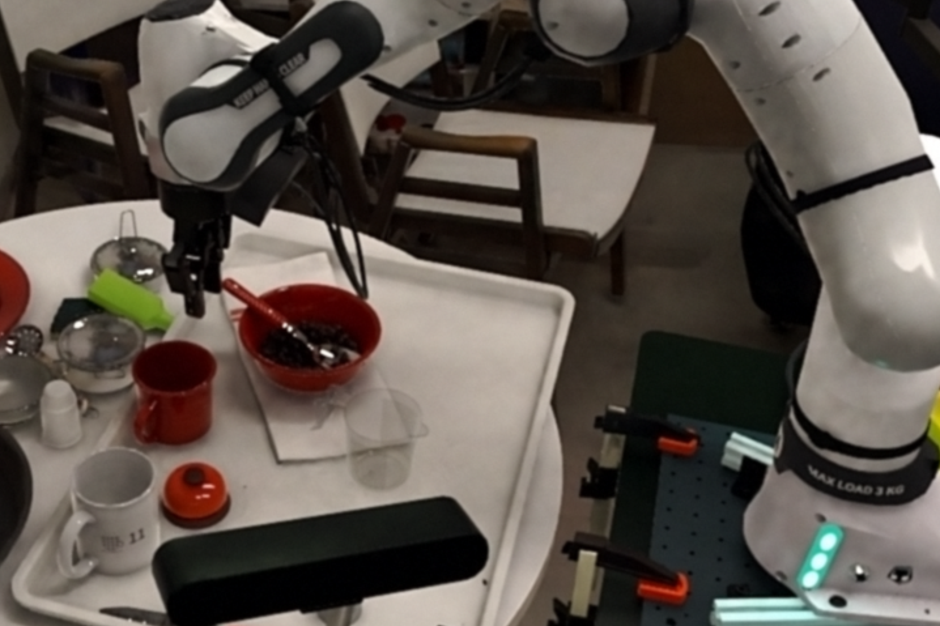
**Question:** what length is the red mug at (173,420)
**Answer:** The overall length of the red mug at (173,420) works out to 0.11 metres.

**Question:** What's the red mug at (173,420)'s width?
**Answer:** The width of the red mug at (173,420) is 0.08 metres.

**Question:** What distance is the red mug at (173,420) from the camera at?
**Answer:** The red mug at (173,420) is at a depth of 1.51 metres.

